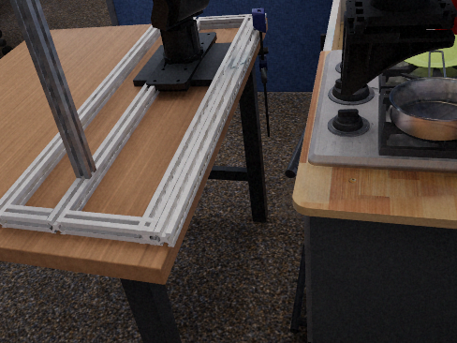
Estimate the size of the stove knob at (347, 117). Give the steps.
Actual span ≈ 2.9 cm
Opposite edges: (347, 108), (347, 132)
Span in the image = 132 − 108 = 24 px
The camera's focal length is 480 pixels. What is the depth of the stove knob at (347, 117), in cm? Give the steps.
Depth = focal length × actual span ÷ span in the image = 480 × 2.9 ÷ 24 = 58.0 cm
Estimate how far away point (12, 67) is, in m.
0.994
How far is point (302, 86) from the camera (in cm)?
167.1
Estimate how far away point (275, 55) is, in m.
1.634
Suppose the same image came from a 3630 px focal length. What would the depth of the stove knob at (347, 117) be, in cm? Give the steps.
Depth = focal length × actual span ÷ span in the image = 3630 × 2.9 ÷ 24 = 438.6 cm
